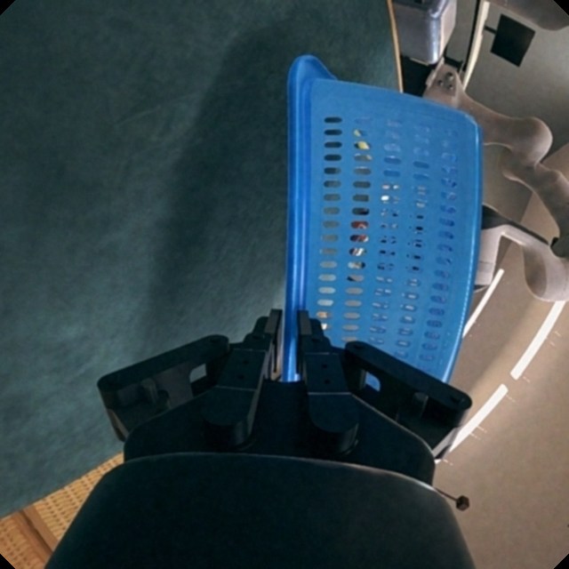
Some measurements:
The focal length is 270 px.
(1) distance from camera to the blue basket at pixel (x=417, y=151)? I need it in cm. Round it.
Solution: 24
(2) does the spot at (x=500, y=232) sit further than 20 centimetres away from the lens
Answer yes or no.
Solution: Yes.
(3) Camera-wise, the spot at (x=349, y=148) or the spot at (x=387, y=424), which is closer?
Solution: spot at (x=387, y=424)
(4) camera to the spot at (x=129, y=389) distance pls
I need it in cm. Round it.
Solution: 7
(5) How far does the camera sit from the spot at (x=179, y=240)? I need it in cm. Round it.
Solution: 21
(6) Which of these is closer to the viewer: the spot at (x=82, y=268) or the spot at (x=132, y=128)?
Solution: spot at (x=132, y=128)
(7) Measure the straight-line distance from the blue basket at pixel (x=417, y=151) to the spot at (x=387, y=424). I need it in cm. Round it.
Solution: 28
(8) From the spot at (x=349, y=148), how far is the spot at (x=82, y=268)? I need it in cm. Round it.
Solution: 18
